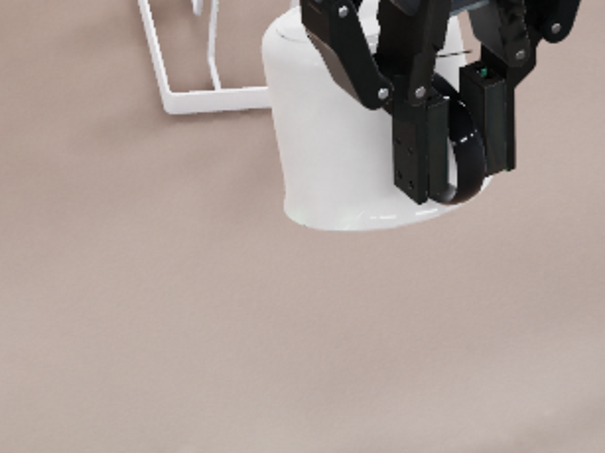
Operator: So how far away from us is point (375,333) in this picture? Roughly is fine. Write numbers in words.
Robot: Six feet
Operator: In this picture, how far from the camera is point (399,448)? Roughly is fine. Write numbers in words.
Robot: Six feet
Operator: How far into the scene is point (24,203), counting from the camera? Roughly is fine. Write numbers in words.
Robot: Six feet
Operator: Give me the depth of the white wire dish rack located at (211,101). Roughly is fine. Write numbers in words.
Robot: Seven feet
